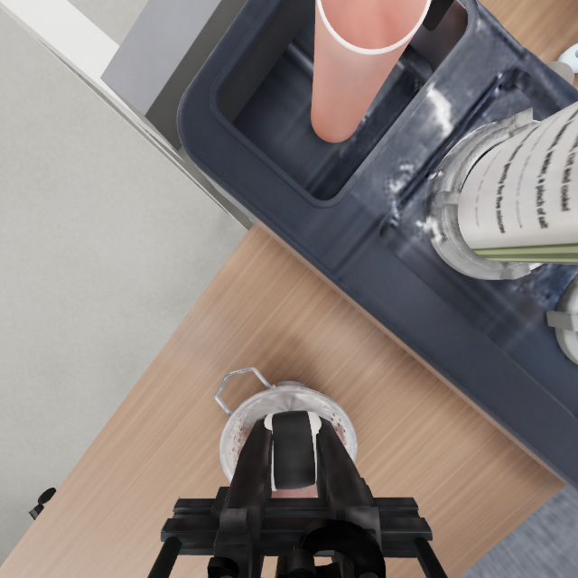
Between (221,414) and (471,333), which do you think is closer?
(471,333)

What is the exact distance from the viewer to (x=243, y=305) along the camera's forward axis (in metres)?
0.149

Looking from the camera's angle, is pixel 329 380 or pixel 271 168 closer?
pixel 271 168

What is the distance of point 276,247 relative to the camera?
0.144 meters

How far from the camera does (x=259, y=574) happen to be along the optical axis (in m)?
0.062

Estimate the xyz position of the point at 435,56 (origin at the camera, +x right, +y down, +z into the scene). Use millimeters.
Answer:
(92, -146, 107)

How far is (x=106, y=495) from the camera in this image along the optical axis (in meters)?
0.170

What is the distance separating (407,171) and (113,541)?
417 millimetres

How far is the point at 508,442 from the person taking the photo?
0.542 feet

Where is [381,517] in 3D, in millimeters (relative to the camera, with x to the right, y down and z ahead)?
(36, 89, 66)

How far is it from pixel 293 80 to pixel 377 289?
0.486 ft

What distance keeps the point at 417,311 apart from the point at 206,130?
0.514 feet

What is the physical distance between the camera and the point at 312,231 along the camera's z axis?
0.097 metres

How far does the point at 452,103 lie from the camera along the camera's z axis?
0.295ft

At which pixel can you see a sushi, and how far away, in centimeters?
(293, 470), 8.7 centimeters

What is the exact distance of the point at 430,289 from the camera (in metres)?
0.101

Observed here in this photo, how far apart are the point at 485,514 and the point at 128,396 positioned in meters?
0.374

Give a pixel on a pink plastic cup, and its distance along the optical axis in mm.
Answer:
[378, 34], 83 mm
